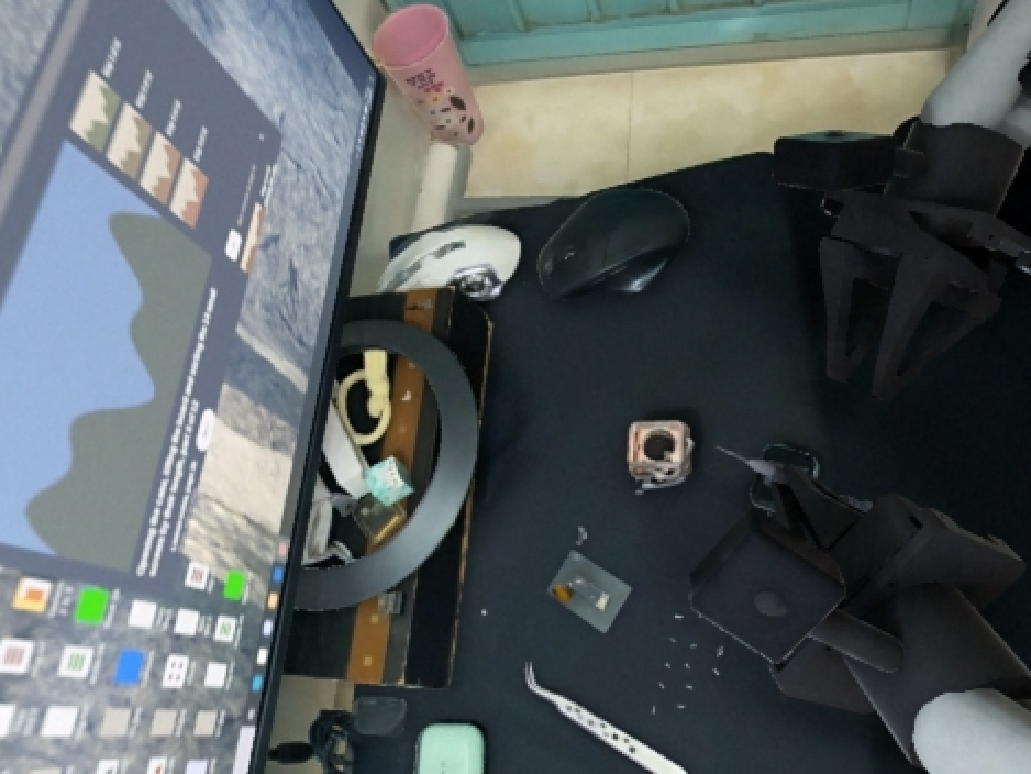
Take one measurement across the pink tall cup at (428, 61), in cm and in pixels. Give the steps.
True span: about 18.5 cm
Opposite edges: (390, 15), (485, 128)
Span in pixels = sqrt((485 - 390)^2 + (128 - 15)^2) = 148 px
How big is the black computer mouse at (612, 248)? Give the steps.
True span: about 11.5 cm
Opposite edges: (563, 298), (666, 195)
Span in pixels = sqrt((666 - 563)^2 + (298 - 195)^2) = 146 px
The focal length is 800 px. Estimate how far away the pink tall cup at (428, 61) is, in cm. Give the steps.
Depth = focal length * true span / span in pixels = 800 * 18.5 / 148 = 100.0 cm
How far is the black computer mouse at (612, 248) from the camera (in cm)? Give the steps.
Depth = focal length * true span / span in pixels = 800 * 11.5 / 146 = 63.0 cm
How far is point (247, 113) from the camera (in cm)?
44.9
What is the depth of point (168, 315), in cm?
37.9
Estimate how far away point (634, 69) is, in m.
1.055
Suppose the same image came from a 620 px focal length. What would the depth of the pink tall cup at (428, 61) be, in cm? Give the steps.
Depth = focal length * true span / span in pixels = 620 * 18.5 / 148 = 77.5 cm
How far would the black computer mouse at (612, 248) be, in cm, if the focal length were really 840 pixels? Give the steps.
Depth = focal length * true span / span in pixels = 840 * 11.5 / 146 = 66.2 cm
